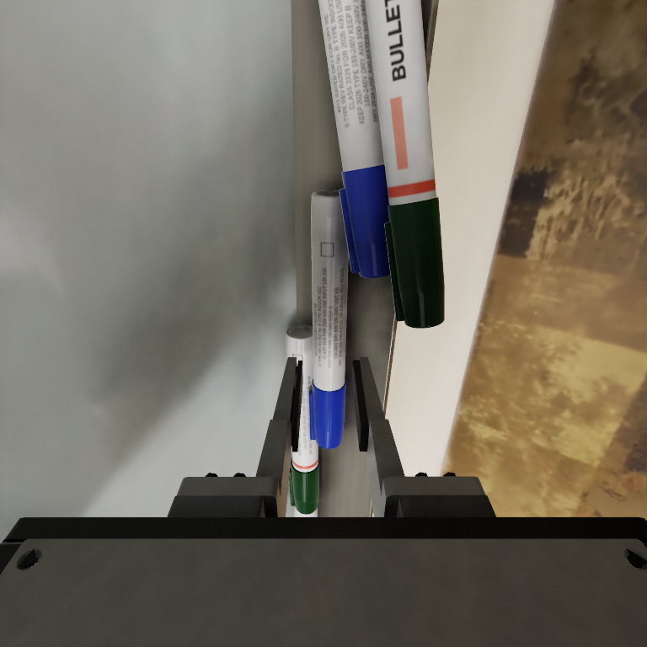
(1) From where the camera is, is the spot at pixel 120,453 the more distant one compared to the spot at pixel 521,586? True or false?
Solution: true
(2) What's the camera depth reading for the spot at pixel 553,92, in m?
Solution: 0.745m
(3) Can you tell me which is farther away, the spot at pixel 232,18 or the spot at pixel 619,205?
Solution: the spot at pixel 619,205
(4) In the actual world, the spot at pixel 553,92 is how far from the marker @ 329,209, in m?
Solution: 0.832m
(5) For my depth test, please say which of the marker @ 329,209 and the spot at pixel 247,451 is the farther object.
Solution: the spot at pixel 247,451
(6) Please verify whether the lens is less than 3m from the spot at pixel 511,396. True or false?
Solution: true
